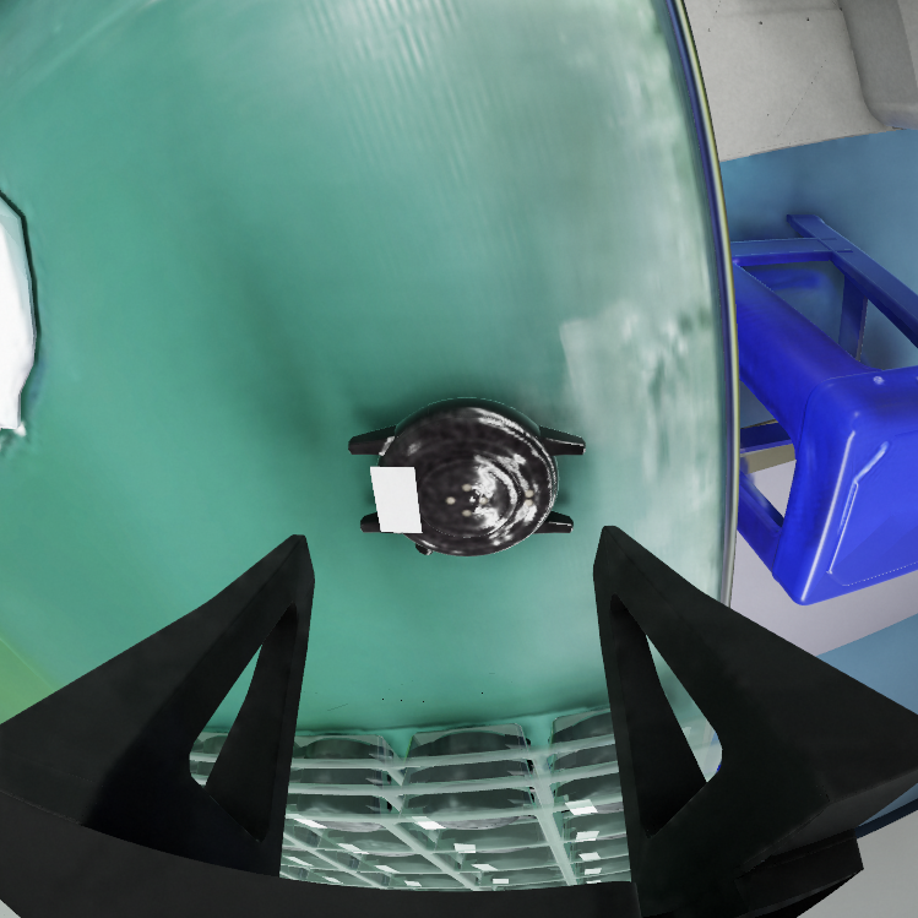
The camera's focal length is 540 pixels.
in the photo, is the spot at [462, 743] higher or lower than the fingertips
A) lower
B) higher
A)
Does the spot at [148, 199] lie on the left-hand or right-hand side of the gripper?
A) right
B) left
B)
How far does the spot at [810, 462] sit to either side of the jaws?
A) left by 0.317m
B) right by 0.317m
B)
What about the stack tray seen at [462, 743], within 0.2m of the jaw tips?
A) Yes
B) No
A)
